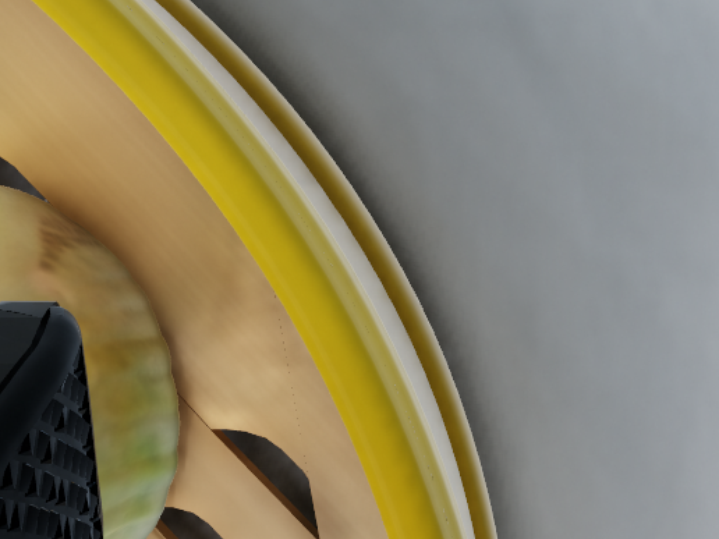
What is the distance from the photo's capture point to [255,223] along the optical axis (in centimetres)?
16.0

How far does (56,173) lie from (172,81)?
0.171ft

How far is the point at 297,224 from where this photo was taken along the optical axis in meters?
0.16

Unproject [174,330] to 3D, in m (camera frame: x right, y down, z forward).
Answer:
(-0.023, 0.008, 0.209)

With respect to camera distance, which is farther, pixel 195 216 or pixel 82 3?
pixel 195 216

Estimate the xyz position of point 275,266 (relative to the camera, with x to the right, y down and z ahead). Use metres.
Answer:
(-0.008, 0.000, 0.160)

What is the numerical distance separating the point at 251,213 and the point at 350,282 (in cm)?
1.3

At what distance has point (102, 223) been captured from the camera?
0.21 metres

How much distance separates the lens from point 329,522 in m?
0.21

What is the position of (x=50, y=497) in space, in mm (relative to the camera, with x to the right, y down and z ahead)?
(-19, 14, 105)

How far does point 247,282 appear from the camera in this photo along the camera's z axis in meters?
0.21

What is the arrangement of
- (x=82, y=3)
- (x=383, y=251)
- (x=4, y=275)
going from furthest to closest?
(x=383, y=251) → (x=4, y=275) → (x=82, y=3)

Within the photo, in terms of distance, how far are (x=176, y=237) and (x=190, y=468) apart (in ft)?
0.10

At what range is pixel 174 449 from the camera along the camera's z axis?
20.7 cm

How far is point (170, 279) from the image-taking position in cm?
20.8

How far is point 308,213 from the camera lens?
0.548ft

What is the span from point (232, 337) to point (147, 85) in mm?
55

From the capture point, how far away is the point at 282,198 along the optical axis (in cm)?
16.3

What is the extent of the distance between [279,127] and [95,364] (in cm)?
4.3

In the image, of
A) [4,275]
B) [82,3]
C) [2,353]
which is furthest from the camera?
[4,275]

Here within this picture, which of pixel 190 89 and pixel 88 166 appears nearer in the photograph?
pixel 190 89

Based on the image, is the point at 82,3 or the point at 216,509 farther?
the point at 216,509

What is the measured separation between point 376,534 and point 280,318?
29mm
